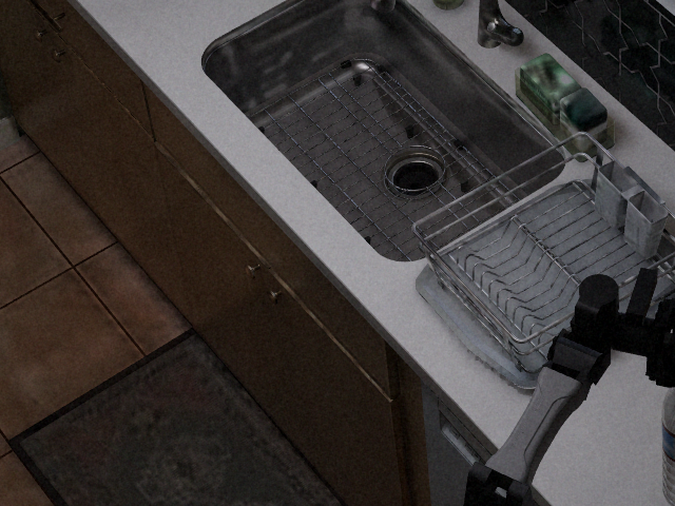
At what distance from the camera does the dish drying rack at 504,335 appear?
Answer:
It's 12.7 ft away.
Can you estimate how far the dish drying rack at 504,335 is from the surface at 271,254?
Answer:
Around 2.3 ft.
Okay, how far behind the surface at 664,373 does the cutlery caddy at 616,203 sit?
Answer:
Approximately 2.0 ft.
